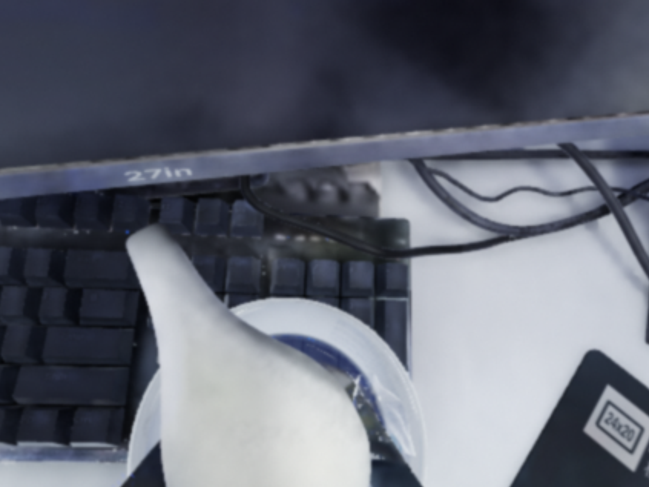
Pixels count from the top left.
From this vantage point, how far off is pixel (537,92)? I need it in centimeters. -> Approx. 15.6 cm
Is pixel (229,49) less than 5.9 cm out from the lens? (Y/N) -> N
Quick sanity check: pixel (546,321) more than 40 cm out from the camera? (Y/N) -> N
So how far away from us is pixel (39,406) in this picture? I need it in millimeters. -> Approx. 236 mm
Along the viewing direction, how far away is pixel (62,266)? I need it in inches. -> Approx. 9.5 in
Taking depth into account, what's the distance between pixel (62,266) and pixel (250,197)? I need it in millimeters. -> Approx. 103 mm
